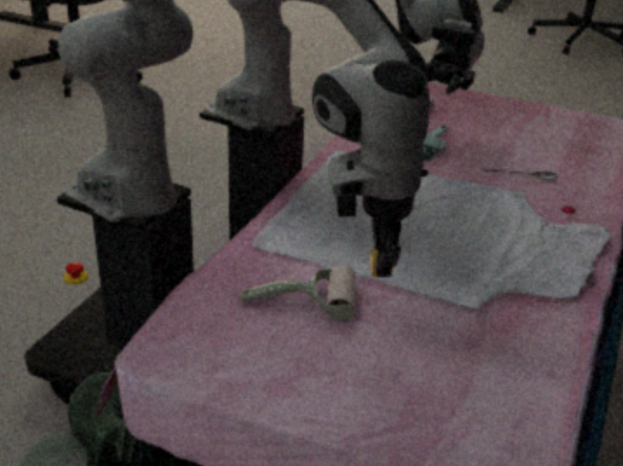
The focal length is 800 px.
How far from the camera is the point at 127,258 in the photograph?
161.9 cm

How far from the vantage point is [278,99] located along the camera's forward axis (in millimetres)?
1928

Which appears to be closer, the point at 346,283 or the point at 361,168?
the point at 361,168

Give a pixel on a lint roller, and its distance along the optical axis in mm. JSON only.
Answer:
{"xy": [339, 314], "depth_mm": 1315}

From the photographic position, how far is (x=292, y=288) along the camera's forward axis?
1.343 m

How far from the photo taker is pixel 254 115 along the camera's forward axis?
6.352 feet

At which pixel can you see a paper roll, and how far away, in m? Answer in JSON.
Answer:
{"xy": [339, 276], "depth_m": 1.361}

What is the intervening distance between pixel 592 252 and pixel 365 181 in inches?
25.17

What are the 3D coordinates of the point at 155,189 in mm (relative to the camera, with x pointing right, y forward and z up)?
(-302, 1558, 84)

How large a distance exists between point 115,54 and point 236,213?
78.8 cm

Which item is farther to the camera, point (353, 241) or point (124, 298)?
point (124, 298)

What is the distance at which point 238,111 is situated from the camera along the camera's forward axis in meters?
1.964

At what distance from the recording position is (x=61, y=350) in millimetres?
2079

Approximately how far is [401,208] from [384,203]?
0.028m

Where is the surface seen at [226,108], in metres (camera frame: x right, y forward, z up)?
(-0.210, 1.984, 0.309)

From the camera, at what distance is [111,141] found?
151.0 centimetres

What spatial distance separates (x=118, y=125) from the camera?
58.23 inches

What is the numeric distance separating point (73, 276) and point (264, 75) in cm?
69.3

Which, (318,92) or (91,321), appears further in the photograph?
(91,321)
